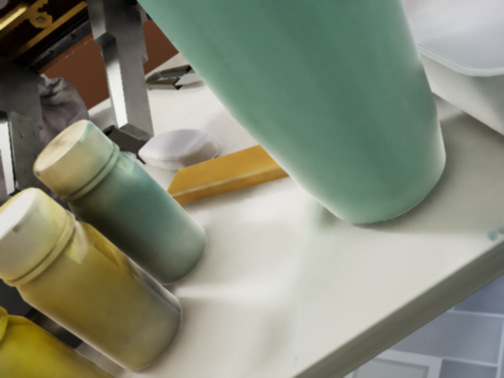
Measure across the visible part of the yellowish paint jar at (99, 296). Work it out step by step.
Actual span ≈ 3.4 cm
Edge pixels: (70, 331), (131, 259)
Span in the image = √((131 - 70)² + (331 - 259)²) = 94 px
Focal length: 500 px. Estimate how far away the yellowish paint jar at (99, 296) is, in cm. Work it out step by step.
Distance from the camera = focal length × actual span / span in the image = 500 × 3.4 / 94 = 18.1 cm
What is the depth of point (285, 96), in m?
0.138
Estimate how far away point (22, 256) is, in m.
0.165
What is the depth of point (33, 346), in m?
0.164
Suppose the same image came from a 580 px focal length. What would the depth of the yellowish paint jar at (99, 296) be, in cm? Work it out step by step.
Distance from the camera = focal length × actual span / span in the image = 580 × 3.4 / 94 = 21.0 cm
